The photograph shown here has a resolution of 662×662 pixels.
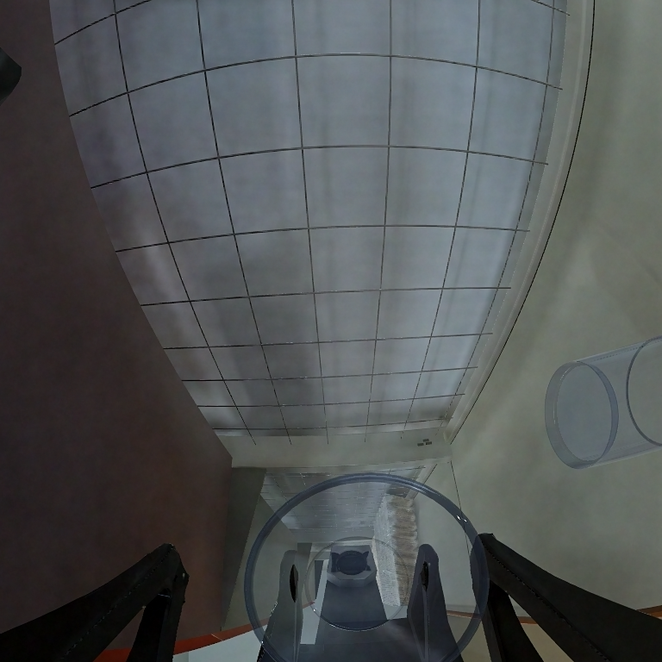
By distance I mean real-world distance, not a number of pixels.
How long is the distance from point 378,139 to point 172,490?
0.399 meters

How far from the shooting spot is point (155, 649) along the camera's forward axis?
0.050m

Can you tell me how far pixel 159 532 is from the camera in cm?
25.5

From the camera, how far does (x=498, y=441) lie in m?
0.350

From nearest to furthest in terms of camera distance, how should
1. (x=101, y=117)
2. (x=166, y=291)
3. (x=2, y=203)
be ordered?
(x=2, y=203), (x=101, y=117), (x=166, y=291)

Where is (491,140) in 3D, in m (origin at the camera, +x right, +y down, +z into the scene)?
(0.143, -0.169, 0.234)

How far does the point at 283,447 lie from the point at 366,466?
0.146 meters

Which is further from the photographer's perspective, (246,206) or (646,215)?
(246,206)

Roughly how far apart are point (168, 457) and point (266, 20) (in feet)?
1.351

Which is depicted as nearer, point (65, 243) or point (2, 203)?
point (2, 203)

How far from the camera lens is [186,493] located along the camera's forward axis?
1.087ft

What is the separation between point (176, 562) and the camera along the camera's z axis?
7.5 centimetres

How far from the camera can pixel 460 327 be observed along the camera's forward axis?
1.313ft

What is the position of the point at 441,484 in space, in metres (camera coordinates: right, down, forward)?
(0.212, 0.295, 0.559)

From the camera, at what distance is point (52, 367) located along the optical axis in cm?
15.7

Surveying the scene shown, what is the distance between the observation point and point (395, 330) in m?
0.400

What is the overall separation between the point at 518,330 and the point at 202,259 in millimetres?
339
